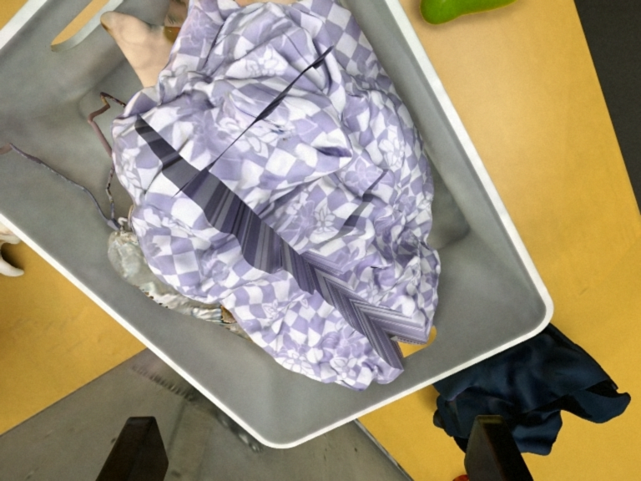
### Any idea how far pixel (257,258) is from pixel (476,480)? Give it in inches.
8 inches

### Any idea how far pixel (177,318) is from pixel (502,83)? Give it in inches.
15 inches

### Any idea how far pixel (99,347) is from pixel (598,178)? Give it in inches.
26 inches

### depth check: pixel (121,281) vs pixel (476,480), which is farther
pixel (121,281)

